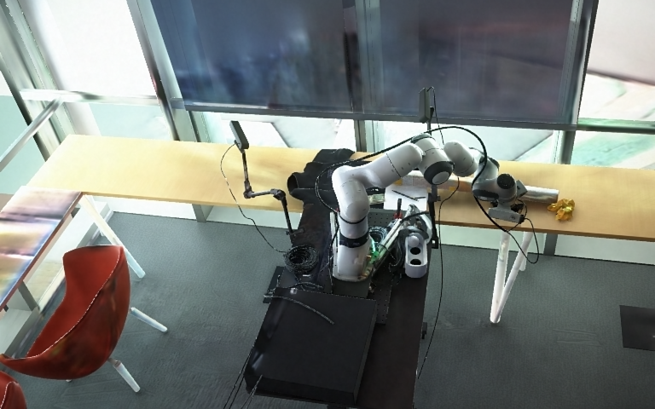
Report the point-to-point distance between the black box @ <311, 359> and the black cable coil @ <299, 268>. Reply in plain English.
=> The distance is about 0.50 m.
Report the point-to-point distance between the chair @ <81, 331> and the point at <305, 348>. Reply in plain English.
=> The distance is about 1.15 m.
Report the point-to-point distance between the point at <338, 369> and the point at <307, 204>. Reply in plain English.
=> The distance is about 0.97 m.
